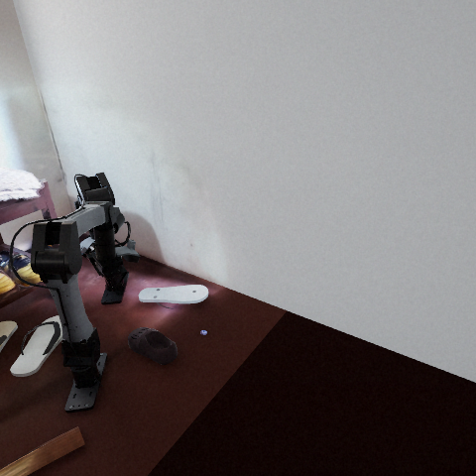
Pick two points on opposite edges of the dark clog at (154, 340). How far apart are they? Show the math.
Physical size ≈ 8.2 cm
Edge pixels: (147, 357), (159, 331)
Size in pixels = √((159 − 147)² + (357 − 331)²) = 29 px
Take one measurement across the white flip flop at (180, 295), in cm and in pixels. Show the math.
Physical size ≈ 24.0 cm
Edge pixels: (138, 299), (208, 294)
Size in pixels = √((208 − 138)² + (299 − 294)²) = 70 px
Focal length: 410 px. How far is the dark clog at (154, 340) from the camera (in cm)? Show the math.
Distance from the camera = focal length × physical size ÷ size in pixels = 410 × 8.2 ÷ 29 = 115.9 cm
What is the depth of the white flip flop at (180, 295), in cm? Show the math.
Distance from the camera = focal length × physical size ÷ size in pixels = 410 × 24.0 ÷ 70 = 140.6 cm
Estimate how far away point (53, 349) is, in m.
1.244
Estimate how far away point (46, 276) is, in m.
0.963
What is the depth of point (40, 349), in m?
1.231
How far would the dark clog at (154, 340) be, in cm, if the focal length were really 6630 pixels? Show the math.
Distance from the camera = focal length × physical size ÷ size in pixels = 6630 × 8.2 ÷ 29 = 1874.7 cm
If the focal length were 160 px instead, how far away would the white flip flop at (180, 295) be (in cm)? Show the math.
Distance from the camera = focal length × physical size ÷ size in pixels = 160 × 24.0 ÷ 70 = 54.9 cm
